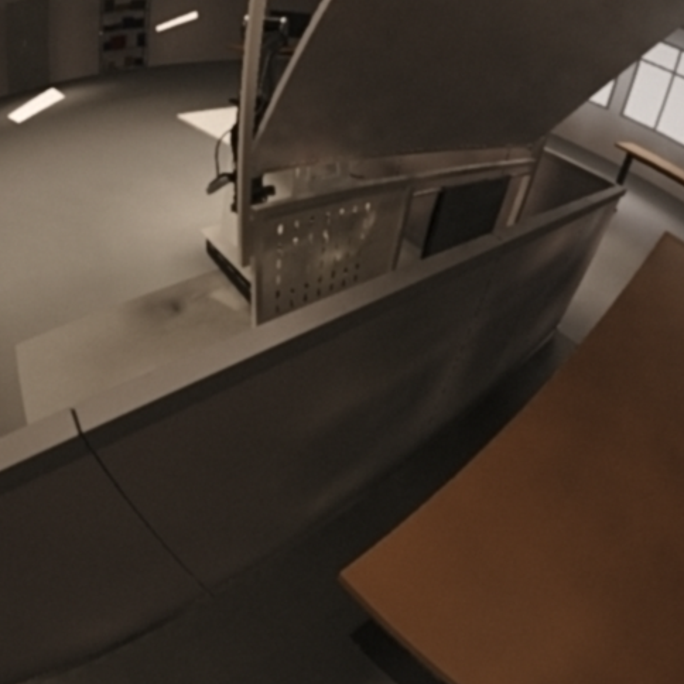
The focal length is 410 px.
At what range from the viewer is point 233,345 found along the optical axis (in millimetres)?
425

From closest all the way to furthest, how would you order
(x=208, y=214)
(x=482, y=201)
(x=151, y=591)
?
(x=151, y=591)
(x=482, y=201)
(x=208, y=214)

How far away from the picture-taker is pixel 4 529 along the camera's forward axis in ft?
1.009

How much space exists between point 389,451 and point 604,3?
116.1 centimetres

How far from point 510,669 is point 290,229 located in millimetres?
791

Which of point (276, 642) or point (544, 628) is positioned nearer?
point (544, 628)

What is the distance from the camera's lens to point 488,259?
2.190 ft

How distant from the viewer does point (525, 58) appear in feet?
2.178

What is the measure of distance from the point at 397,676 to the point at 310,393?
29.46 inches

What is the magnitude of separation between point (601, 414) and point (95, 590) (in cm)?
79.5

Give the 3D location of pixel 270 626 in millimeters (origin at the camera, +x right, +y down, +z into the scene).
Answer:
(-188, 693, 821)

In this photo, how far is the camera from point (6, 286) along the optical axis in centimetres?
152.6

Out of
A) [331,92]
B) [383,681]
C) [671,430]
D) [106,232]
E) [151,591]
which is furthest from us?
[106,232]

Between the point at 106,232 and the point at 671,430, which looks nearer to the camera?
the point at 671,430

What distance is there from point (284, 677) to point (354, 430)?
649 mm

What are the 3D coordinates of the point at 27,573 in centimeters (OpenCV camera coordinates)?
(-41.3, 30.8, 36.5)

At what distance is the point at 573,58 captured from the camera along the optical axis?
28.37 inches

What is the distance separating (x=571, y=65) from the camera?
2.481 feet

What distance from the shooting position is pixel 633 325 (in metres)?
0.616

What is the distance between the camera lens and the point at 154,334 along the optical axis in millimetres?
1468

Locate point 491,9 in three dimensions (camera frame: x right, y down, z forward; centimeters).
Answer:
(23.3, -54.1, 47.5)

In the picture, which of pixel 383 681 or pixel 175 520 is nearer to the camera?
pixel 175 520

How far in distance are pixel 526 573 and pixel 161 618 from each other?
0.841m
